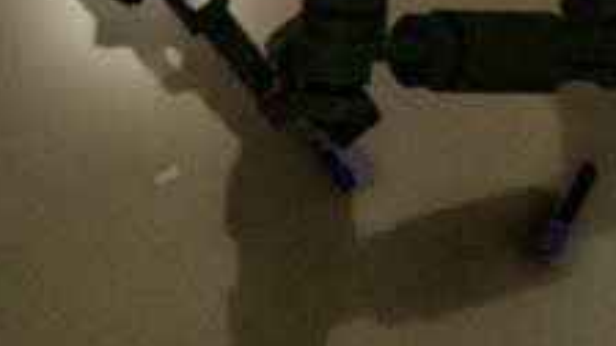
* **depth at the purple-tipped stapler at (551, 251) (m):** 4.55
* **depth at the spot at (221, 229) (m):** 4.57
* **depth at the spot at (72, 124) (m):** 4.57
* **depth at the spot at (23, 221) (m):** 4.55
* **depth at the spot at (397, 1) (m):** 4.61
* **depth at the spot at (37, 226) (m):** 4.55
